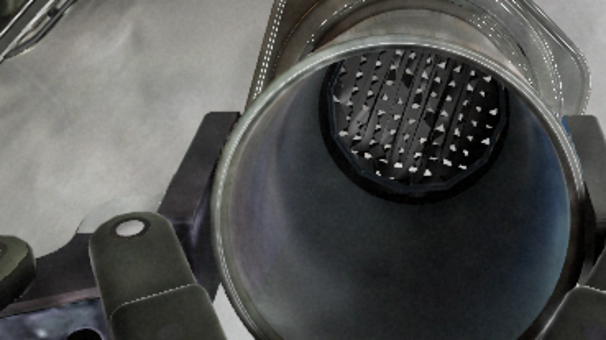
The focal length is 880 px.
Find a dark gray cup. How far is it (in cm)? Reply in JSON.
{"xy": [381, 257], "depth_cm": 21.6}
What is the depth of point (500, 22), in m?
0.255
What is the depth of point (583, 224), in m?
0.147
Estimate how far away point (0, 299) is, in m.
0.118
